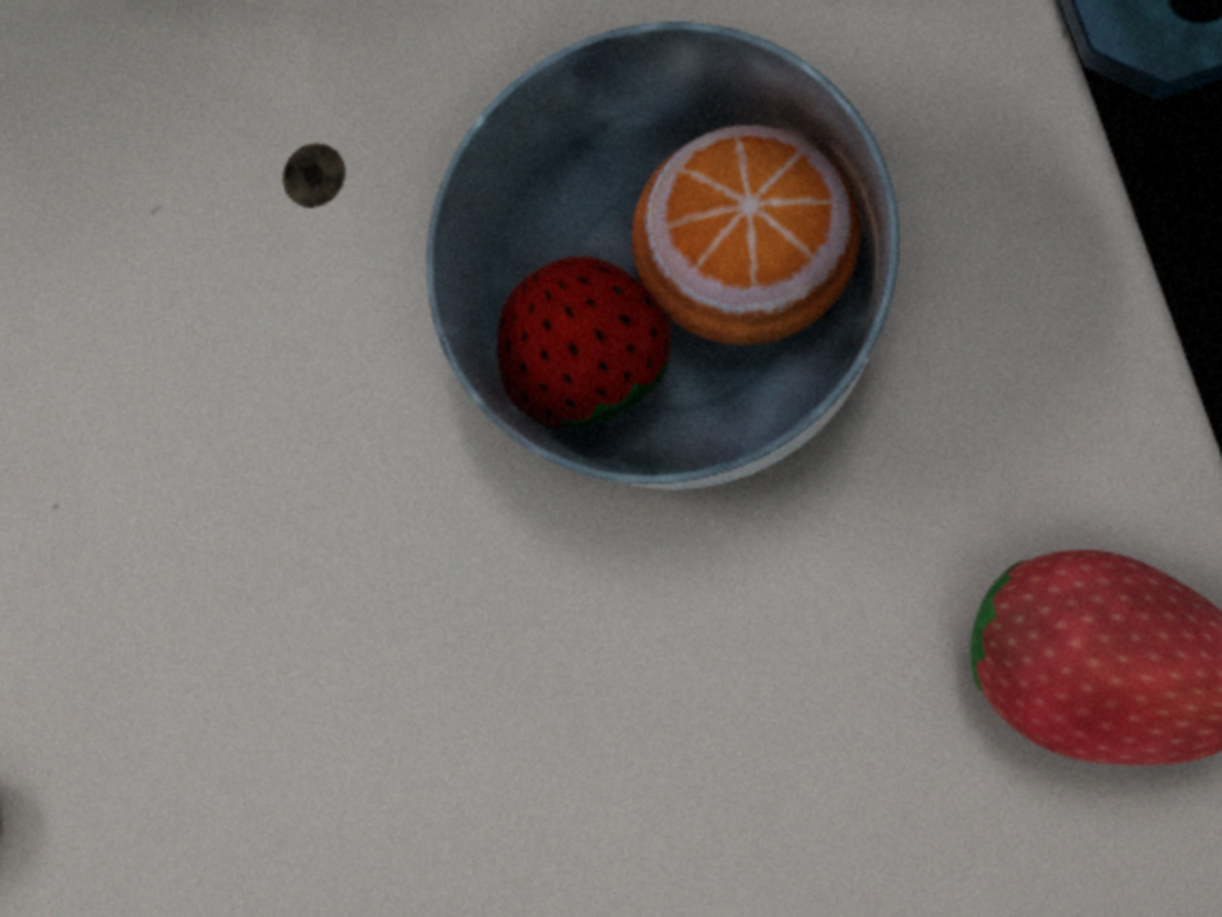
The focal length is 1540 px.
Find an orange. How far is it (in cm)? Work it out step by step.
Location: (718, 215)
Opposite edges: (658, 303), (835, 166)
Apparent size = sqrt((835 - 658)**2 + (303 - 166)**2) = 224 px
Physical size ~ 5.5 cm
Distance = focal length * physical size / apparent size = 1540 * 5.5 / 224 = 37.8 cm
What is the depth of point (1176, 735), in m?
0.338
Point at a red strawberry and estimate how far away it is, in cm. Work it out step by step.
Location: (1070, 646)
Opposite edges: (1100, 550), (1100, 763)
Apparent size = 763 - 550 = 213 px
Physical size ~ 4.9 cm
Distance = focal length * physical size / apparent size = 1540 * 4.9 / 213 = 35.4 cm
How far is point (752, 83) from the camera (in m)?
0.390
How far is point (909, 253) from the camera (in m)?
0.406
